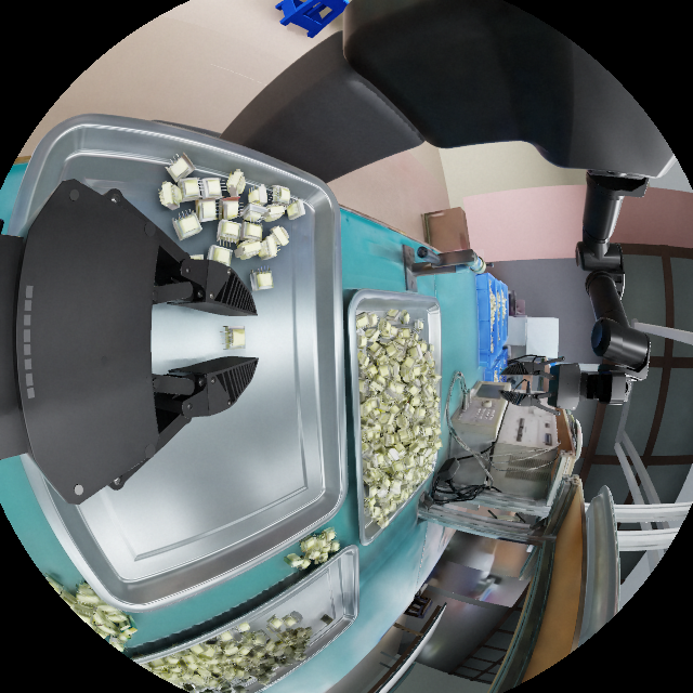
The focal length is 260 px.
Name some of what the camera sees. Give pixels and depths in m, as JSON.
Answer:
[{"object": "transformer", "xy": [235, 339], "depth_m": 0.181}, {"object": "blue divided bin", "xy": [485, 353], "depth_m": 0.896}]

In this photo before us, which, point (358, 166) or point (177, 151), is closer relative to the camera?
point (177, 151)

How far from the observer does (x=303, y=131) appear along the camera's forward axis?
0.238m

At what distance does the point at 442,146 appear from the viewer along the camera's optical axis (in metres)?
0.266

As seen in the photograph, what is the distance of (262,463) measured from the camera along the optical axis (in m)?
0.214

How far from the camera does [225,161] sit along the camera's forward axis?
16.2 centimetres

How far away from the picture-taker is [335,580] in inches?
11.68

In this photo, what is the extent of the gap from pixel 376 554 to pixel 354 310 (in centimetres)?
45.5

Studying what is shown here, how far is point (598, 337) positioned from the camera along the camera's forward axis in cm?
33.1

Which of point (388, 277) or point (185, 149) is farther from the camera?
point (388, 277)

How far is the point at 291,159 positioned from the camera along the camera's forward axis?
300 mm

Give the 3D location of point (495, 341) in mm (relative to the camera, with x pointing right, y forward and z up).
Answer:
(670, 1049, 22)

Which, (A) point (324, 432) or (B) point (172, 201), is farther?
(A) point (324, 432)

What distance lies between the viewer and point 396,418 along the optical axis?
1.147 feet

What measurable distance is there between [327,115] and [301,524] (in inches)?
17.66

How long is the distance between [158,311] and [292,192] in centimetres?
17.0

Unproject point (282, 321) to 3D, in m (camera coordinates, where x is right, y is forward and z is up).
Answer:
(-0.058, 0.231, 0.023)

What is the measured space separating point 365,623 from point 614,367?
78.7 cm
